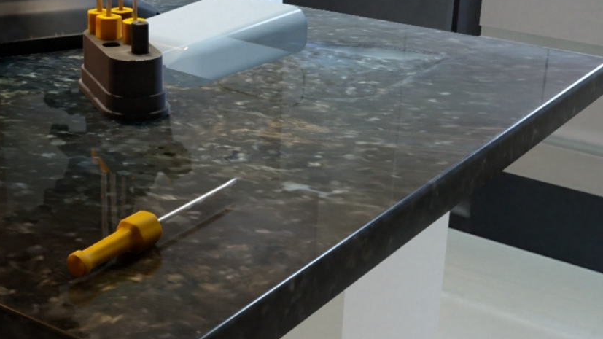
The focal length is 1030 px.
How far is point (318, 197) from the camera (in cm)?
57.7
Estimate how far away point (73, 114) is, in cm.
70.6
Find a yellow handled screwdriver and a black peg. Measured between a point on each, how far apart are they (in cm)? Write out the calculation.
Yellow handled screwdriver: pixel (145, 223), depth ≈ 50.4 cm
Black peg: pixel (136, 33), depth ≈ 69.1 cm
Gap across the image ≈ 11.7 cm
Depth gap = 69.1 - 50.4 = 18.7 cm
Distance = √(gap across the image² + depth gap²) = √(11.7² + 18.7²) = 22.1 cm
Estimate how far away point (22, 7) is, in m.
0.845
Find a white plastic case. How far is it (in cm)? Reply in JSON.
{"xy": [219, 32], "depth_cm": 78.0}
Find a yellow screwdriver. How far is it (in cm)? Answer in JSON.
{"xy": [105, 24], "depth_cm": 72.3}
